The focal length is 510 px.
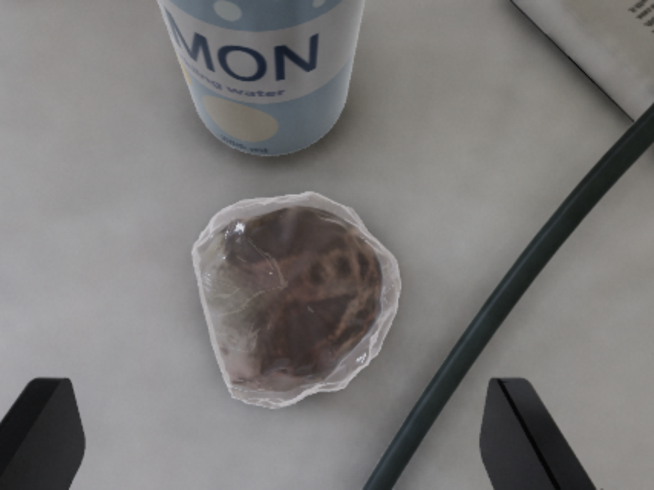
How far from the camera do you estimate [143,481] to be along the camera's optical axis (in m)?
0.185

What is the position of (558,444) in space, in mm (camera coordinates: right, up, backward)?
(39, -33, -88)

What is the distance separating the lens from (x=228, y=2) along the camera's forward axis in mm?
124

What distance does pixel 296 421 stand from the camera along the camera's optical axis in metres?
0.193

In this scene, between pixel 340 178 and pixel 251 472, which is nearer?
pixel 251 472

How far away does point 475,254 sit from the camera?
0.213 meters

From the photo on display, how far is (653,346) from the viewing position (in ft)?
0.682

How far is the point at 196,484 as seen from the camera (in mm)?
186

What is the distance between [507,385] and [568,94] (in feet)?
0.581

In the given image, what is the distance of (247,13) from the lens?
0.417 ft

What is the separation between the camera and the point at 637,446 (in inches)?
7.81

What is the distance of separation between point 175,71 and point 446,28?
12.5cm

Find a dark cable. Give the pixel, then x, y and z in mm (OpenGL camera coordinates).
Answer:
[441,378], at (38, -44, -171)

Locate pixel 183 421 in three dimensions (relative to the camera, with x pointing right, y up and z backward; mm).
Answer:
(-54, -66, -191)

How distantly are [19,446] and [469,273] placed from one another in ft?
0.555

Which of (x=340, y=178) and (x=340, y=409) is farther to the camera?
(x=340, y=178)

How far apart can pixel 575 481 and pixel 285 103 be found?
0.133 meters

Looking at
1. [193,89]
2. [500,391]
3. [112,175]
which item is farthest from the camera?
[112,175]
